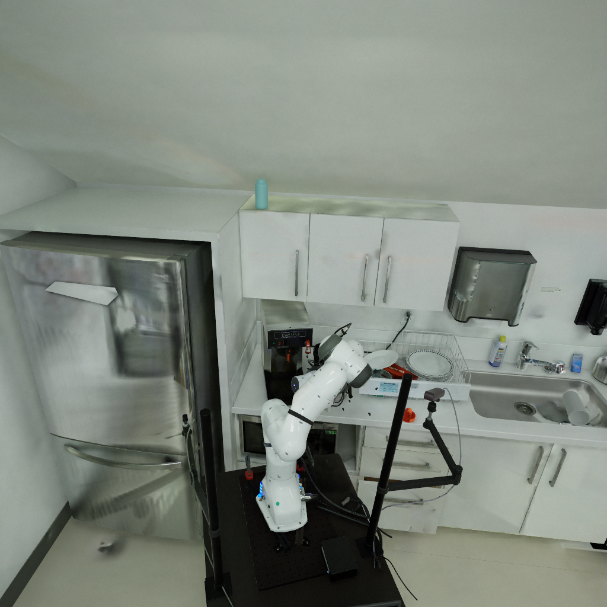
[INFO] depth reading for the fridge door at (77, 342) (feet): 6.0
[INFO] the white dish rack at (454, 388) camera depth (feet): 7.2
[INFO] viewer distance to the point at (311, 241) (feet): 6.8
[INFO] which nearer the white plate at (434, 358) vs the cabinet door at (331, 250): cabinet door
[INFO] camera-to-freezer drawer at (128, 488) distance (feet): 7.2
